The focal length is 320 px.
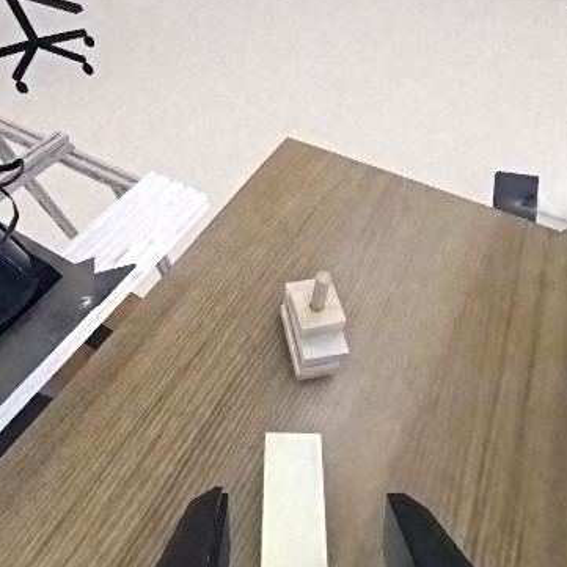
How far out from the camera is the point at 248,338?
0.844ft

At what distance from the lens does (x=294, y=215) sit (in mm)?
330

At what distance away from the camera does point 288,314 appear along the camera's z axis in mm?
236

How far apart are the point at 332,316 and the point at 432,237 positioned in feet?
0.58

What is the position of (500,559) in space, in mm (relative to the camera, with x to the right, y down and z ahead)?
(128, 165, 186)

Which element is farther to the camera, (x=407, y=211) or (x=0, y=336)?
(x=407, y=211)

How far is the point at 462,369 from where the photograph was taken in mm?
247

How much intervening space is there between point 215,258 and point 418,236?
0.20 meters

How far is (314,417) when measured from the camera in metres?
0.23

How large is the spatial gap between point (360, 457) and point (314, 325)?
0.324ft

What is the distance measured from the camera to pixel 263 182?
0.36 m

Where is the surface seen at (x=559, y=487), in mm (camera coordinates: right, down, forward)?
(179, 134, 207)

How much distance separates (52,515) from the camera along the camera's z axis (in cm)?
19.1

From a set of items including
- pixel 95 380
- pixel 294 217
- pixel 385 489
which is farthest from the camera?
pixel 294 217

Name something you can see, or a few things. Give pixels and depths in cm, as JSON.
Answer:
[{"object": "white block", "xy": [314, 347], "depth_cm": 20.7}, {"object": "light square block", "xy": [299, 310], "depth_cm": 20.4}]

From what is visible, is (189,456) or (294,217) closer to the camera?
(189,456)

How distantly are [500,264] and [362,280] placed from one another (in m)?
0.13

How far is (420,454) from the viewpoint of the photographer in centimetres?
21.5
